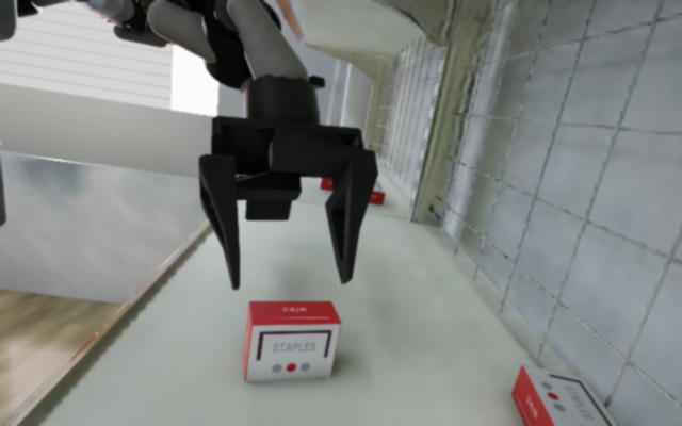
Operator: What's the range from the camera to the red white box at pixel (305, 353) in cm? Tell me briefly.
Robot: Its depth is about 22.4 cm.
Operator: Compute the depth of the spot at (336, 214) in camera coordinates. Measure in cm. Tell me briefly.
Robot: Maybe 29.0 cm.
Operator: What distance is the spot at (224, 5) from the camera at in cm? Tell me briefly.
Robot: The depth is 27.5 cm.
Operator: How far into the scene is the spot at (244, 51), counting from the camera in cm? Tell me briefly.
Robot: Somewhere near 27.5 cm.
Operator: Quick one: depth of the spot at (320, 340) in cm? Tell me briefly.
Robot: Looks like 22.4 cm.
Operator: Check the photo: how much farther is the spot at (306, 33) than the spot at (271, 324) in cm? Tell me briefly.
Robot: Around 95.6 cm, I think.
